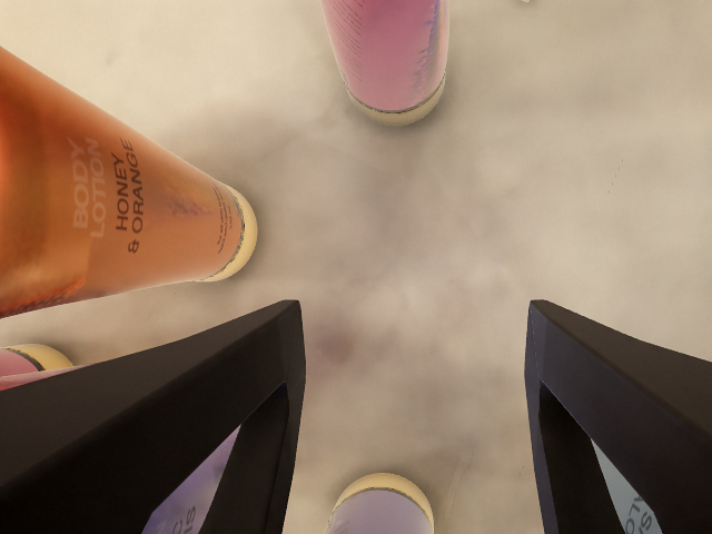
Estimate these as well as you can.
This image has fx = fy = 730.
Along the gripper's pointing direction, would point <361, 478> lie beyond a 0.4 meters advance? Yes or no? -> no
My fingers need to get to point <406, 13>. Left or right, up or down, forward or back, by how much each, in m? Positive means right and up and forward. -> (-0.004, 0.035, 0.107)
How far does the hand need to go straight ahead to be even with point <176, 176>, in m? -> 0.143
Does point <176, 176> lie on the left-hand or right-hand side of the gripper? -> left
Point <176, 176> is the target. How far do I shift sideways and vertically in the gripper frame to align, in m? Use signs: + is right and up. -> (-0.085, -0.024)
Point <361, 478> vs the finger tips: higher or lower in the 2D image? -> lower
